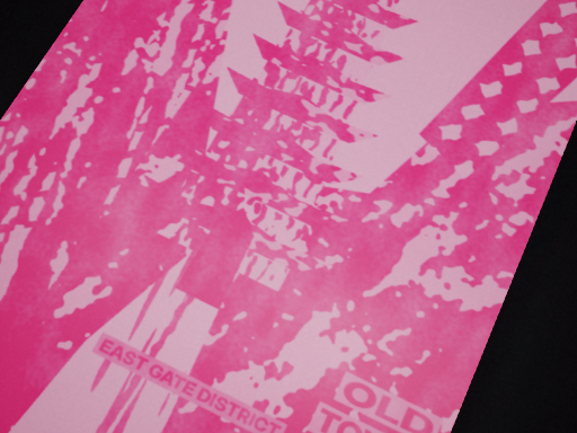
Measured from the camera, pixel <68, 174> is 514 mm away.
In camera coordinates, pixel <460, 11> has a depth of 572 mm.
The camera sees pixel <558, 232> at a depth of 521 mm.
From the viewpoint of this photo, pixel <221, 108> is 536 mm away.
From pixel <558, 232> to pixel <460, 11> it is 158 mm.
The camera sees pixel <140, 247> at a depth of 501 mm.
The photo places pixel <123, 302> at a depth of 489 mm.
